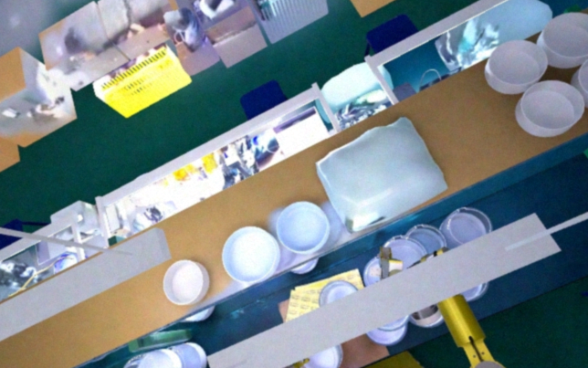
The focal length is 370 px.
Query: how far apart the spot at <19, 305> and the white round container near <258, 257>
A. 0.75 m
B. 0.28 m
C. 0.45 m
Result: A
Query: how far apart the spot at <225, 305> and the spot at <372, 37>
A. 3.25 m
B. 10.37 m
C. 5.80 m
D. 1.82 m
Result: D
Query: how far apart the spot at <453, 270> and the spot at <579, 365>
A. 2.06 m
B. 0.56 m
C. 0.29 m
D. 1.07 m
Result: A
